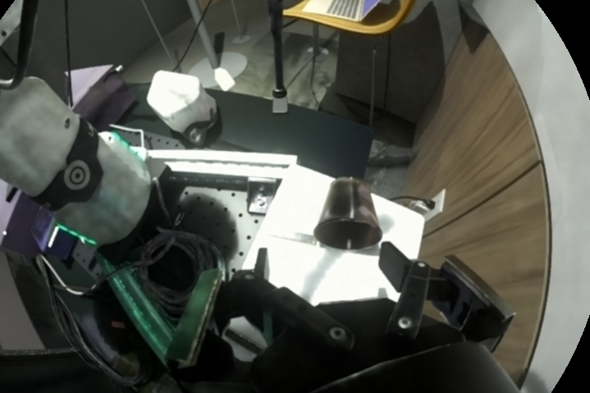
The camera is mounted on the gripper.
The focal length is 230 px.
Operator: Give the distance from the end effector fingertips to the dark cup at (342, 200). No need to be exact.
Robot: 3 inches
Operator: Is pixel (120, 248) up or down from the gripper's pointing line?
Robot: Down
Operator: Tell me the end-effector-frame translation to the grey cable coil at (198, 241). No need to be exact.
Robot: Left: 6 inches; down: 2 inches; forward: 5 inches
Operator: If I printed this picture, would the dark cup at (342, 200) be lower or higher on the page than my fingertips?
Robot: Higher
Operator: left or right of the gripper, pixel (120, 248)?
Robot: Left
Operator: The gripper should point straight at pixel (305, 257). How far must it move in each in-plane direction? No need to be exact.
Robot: Left: 0 inches; down: 2 inches
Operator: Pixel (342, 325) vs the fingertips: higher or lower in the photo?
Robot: Lower
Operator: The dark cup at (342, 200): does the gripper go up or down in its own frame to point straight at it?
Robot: Up
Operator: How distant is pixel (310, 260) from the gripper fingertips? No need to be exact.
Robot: 4 inches
